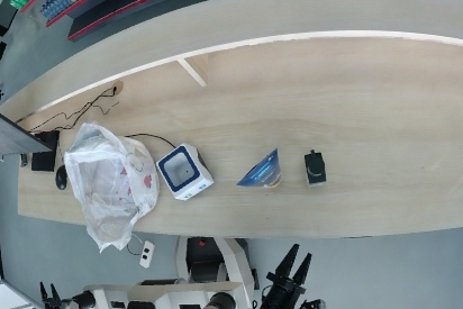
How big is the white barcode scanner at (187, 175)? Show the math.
Real size ~ 12.3 cm
Endpoints: (173, 150), (197, 193)
Size in the image = sqrt((197 - 173)**2 + (193 - 150)**2) = 49 px
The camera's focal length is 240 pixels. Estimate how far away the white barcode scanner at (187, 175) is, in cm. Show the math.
Distance from the camera = focal length * real size / size in the image = 240 * 12.3 / 49 = 60.2 cm
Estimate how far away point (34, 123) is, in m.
0.959
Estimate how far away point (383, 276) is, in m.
1.266
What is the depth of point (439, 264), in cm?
112.8
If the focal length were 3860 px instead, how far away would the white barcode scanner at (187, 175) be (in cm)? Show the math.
Distance from the camera = focal length * real size / size in the image = 3860 * 12.3 / 49 = 968.9 cm
